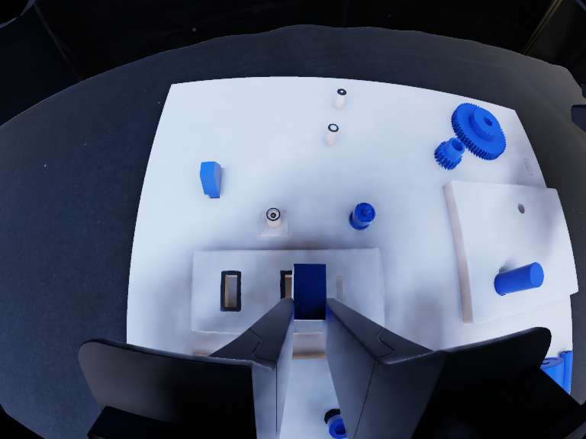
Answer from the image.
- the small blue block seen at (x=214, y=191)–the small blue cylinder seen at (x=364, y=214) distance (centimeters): 9.7
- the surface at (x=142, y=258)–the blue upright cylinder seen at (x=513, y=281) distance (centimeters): 24.9
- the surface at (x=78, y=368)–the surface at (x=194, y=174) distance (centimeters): 17.9
